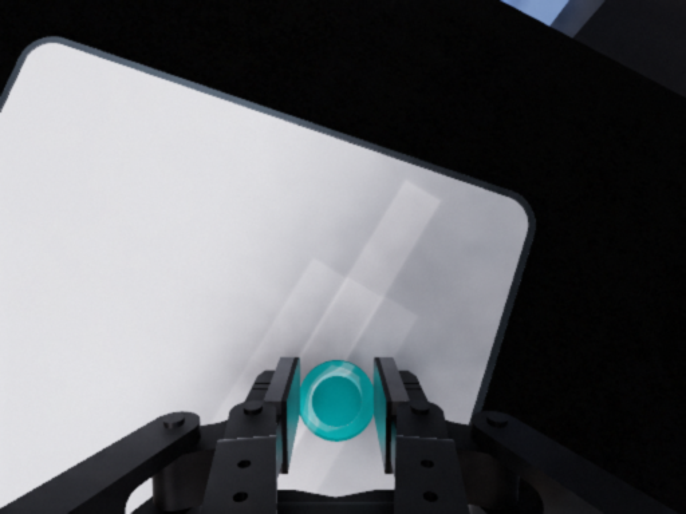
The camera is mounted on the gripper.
<question>how far away is the spot at pixel (279, 134) from the camera in this shot
A. 18 cm B. 106 cm C. 32 cm D. 58 cm</question>
<answer>A</answer>
<question>Estimate the distance between the camera and the teal token located at (345, 398).
A. 27 cm B. 89 cm C. 49 cm D. 15 cm</question>
<answer>D</answer>
<question>What's the z-distance of the spot at pixel (483, 293) from the camera?
A. 10 cm B. 17 cm</question>
<answer>B</answer>
<question>How far does the camera sit from the spot at pixel (102, 79)?
A. 10 cm B. 18 cm C. 32 cm</question>
<answer>B</answer>
<question>Compute the norm of the vector from the teal token located at (345, 398) to the spot at pixel (102, 79).
A. 7 cm B. 11 cm C. 25 cm D. 17 cm</question>
<answer>D</answer>
<question>What depth would a depth sensor at the camera report for the spot at pixel (156, 363)?
A. 5 cm B. 17 cm C. 9 cm</question>
<answer>B</answer>
<question>Give me the range from the camera to the spot at pixel (433, 189).
A. 32 cm B. 59 cm C. 18 cm D. 10 cm</question>
<answer>C</answer>
